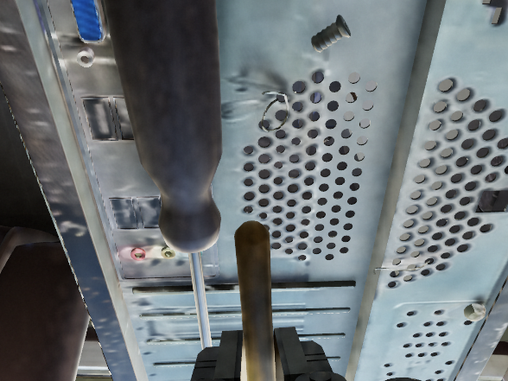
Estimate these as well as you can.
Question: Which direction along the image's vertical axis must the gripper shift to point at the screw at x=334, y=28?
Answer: Up.

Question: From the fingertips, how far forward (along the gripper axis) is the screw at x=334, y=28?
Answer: 7 mm.

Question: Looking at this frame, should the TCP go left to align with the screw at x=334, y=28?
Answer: No.

